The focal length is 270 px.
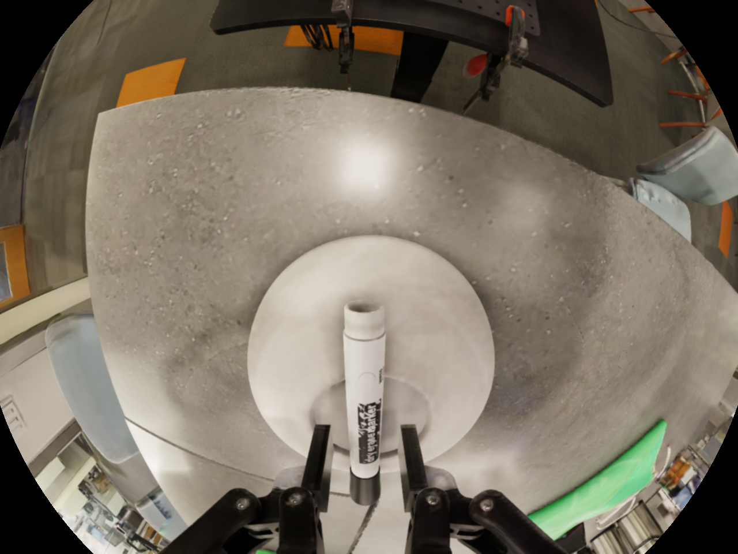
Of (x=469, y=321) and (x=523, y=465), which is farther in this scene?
(x=523, y=465)

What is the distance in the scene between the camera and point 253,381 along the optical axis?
0.432 feet

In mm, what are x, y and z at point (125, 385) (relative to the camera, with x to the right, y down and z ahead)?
(-290, 129, 209)

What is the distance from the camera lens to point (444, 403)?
0.397 ft

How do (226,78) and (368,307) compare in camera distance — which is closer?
(368,307)

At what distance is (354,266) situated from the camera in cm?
12.8

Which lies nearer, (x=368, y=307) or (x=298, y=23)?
(x=368, y=307)

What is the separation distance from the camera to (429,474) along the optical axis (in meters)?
0.08

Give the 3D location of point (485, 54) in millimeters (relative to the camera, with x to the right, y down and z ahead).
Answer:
(188, -359, 301)

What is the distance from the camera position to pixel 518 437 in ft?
0.70

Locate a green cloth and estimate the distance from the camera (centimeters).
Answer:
(564,510), 24.4 centimeters

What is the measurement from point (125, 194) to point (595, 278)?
1.346 ft

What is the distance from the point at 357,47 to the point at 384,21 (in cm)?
102.2

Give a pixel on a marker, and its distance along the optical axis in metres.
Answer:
[369,333], 0.093 metres

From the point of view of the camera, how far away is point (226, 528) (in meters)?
0.05

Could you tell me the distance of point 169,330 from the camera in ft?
0.61

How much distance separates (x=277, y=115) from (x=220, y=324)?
15.6 centimetres

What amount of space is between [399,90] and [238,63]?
3.266 feet

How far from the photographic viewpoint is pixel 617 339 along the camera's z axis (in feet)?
0.62
